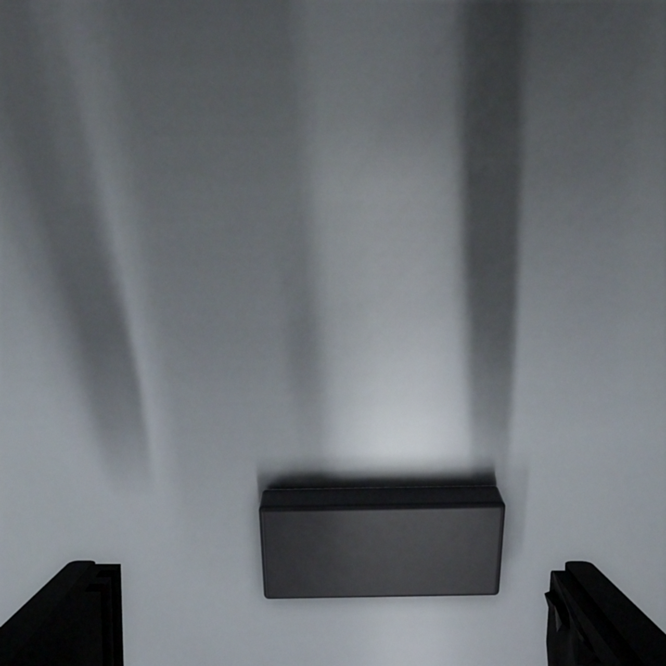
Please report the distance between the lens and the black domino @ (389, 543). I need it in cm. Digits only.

12.2

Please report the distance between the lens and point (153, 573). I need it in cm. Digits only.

13.3

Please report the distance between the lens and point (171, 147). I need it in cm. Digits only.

10.7

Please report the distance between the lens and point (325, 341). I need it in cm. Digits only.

11.7

